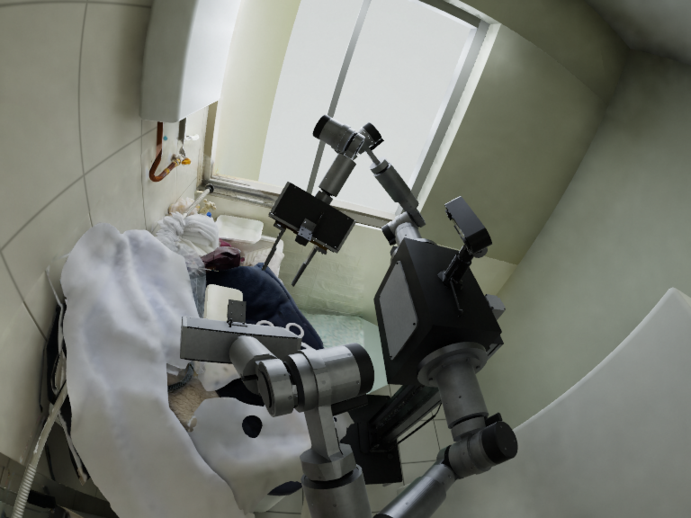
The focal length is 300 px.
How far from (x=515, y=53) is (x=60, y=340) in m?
1.84

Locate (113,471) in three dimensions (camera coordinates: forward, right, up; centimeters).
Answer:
(36.2, -45.0, -41.4)

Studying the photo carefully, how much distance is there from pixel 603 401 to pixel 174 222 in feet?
4.58

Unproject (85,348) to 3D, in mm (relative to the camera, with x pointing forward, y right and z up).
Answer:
(438, -531, -182)

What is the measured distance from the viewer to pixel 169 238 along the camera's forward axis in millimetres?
834

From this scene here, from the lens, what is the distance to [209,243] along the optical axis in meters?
1.07

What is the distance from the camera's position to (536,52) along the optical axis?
0.97 m

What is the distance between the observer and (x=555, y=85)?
1.06 meters

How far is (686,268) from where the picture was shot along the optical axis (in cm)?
66.8

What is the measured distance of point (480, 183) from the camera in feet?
4.62

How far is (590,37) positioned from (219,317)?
193.6 centimetres

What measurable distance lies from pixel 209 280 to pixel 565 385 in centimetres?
170.0

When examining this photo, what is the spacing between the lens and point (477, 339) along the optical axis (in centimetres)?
58.4

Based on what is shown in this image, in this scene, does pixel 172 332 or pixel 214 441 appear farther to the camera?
pixel 172 332

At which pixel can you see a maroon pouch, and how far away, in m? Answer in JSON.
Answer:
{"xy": [220, 255], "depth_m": 0.817}

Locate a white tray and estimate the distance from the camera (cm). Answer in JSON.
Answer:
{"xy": [228, 228], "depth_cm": 140.8}

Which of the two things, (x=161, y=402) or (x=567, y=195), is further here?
(x=567, y=195)

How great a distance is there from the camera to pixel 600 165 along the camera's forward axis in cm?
117.9

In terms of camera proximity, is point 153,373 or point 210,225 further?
point 210,225
